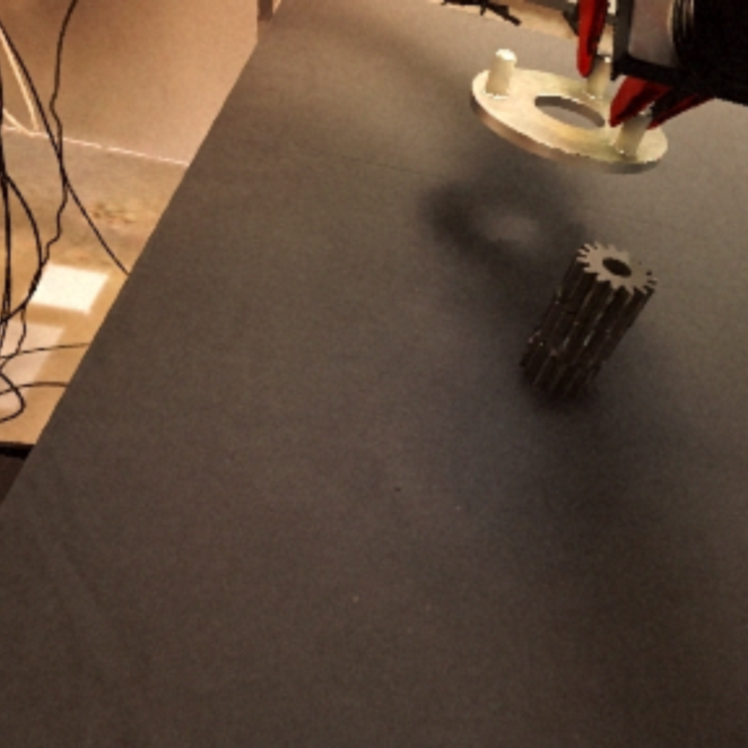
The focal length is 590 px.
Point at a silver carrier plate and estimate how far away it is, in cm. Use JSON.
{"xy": [629, 146], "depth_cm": 35.9}
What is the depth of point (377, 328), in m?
0.335
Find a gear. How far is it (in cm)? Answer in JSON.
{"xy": [616, 279], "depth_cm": 28.4}
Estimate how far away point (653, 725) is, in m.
0.216
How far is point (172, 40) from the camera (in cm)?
112.8
